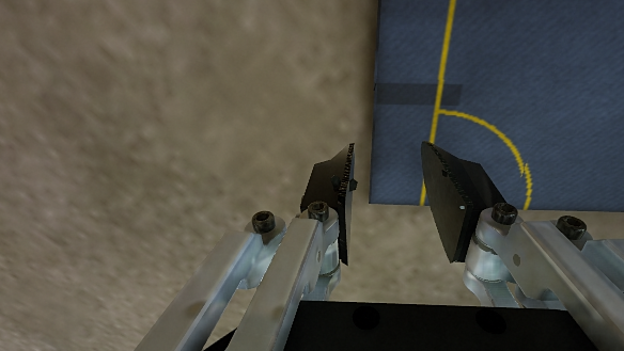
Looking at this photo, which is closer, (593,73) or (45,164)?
(593,73)

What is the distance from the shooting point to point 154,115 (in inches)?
6.70

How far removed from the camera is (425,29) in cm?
11.9

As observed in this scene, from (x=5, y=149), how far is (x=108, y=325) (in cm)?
16.5

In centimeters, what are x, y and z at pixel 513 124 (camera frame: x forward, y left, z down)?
(12.8, -9.8, -2.5)

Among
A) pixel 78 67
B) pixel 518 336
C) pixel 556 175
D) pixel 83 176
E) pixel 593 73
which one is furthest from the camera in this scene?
pixel 83 176

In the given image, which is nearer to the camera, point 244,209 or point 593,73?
point 593,73

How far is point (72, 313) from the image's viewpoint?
0.270 m

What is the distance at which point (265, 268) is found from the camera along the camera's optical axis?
65 mm

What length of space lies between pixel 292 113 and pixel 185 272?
0.151 m

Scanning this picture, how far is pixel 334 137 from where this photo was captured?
157 millimetres

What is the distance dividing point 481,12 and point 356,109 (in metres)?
0.067

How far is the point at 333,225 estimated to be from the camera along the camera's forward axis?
0.228 ft

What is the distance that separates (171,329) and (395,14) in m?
0.129

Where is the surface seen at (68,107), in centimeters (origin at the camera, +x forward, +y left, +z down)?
(17.7, 13.0, -3.7)

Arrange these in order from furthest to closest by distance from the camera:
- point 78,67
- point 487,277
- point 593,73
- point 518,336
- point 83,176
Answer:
1. point 83,176
2. point 78,67
3. point 593,73
4. point 487,277
5. point 518,336

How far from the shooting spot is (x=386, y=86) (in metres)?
0.132

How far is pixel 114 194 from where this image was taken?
201 mm

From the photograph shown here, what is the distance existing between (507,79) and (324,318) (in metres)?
0.131

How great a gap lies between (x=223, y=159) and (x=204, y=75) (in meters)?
0.046

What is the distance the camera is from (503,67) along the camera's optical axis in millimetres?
119

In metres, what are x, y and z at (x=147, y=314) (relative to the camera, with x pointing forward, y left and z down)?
(0.256, 0.134, 0.117)

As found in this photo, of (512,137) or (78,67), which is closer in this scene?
(512,137)
